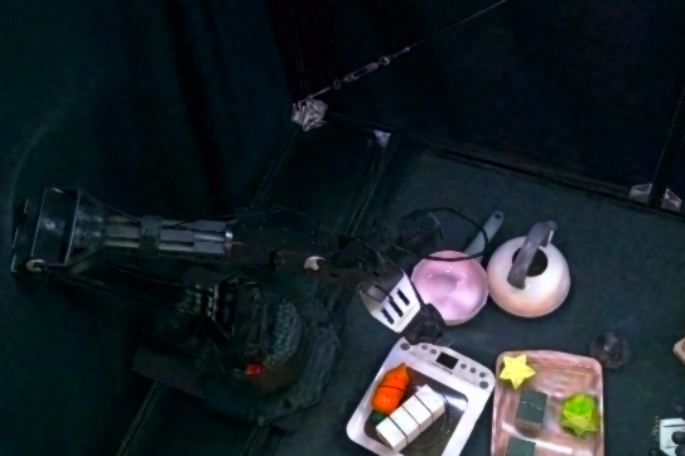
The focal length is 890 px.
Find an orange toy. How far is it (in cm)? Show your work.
Pixel: (385, 401)
Opposite edges: (375, 420), (391, 388)
Apparent size = √((391 - 375)² + (420 - 388)²) = 36 px
Real size ≈ 4.8 cm
Distance from the camera = focal length · real size / apparent size = 890 · 4.8 / 36 = 118.7 cm
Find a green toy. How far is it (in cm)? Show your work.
Pixel: (579, 418)
Opposite edges: (576, 433), (587, 394)
Apparent size = √((587 - 576)² + (433 - 394)²) = 41 px
Real size ≈ 5.5 cm
Distance from the camera = focal length · real size / apparent size = 890 · 5.5 / 41 = 119.4 cm
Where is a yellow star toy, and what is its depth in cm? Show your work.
Pixel: (514, 369)
Opposite edges: (499, 381), (526, 362)
Apparent size = √((526 - 499)² + (381 - 362)²) = 33 px
Real size ≈ 4.5 cm
Distance from the camera = focal length · real size / apparent size = 890 · 4.5 / 33 = 121.4 cm
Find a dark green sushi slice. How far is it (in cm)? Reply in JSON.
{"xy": [526, 420], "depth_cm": 120.2}
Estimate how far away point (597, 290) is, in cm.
133.9
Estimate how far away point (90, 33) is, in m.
0.940
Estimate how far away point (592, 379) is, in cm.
126.4
